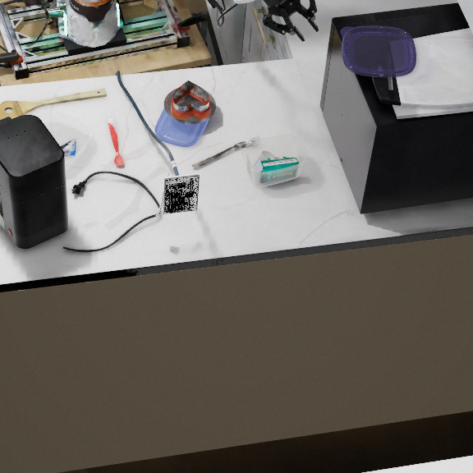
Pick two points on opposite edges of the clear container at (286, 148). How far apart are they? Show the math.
True size ≈ 15.9 cm
Opposite edges: (247, 168), (307, 150)
Size in the image = √((307 − 247)² + (168 − 150)²) = 63 px
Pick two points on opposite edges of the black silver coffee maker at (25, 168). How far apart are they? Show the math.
True size ≈ 30.7 cm
Opposite edges: (19, 116), (36, 245)
Size in the image = √((36 − 19)² + (245 − 116)²) = 130 px
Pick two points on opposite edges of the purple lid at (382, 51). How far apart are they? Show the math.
True size ≈ 17.3 cm
Opposite edges: (341, 51), (416, 51)
Size in the image = 416 − 341 = 75 px
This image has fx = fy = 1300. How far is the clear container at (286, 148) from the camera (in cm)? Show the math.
Distance from the camera = focal length × true size / size in the image = 1300 × 15.9 / 63 = 328.1 cm
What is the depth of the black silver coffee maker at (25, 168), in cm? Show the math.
Distance from the camera = focal length × true size / size in the image = 1300 × 30.7 / 130 = 307.0 cm
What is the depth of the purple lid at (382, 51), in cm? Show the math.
Distance from the camera = focal length × true size / size in the image = 1300 × 17.3 / 75 = 299.9 cm
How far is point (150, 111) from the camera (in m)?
3.336
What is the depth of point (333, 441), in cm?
381.2
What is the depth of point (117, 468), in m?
3.709
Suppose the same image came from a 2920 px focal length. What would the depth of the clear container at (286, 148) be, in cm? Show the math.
Distance from the camera = focal length × true size / size in the image = 2920 × 15.9 / 63 = 737.0 cm
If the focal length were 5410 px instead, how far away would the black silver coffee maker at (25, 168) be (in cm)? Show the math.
Distance from the camera = focal length × true size / size in the image = 5410 × 30.7 / 130 = 1277.6 cm
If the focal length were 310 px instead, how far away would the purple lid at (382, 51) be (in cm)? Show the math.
Distance from the camera = focal length × true size / size in the image = 310 × 17.3 / 75 = 71.5 cm
